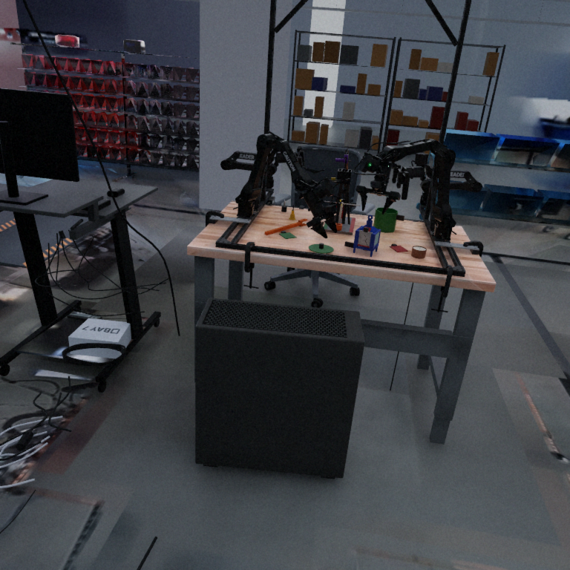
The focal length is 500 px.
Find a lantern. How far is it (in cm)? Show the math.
Pixel: (369, 223)
Opposite edges: (356, 229), (379, 234)
Apparent size = sqrt((379 - 356)^2 + (234 - 229)^2) = 24 px
Actual size: about 10.1 cm
Depth = focal length * actual size / apparent size = 500 * 10.1 / 24 = 210.4 cm
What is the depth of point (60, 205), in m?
2.067
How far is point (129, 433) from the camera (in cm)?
220.6
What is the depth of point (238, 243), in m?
2.029
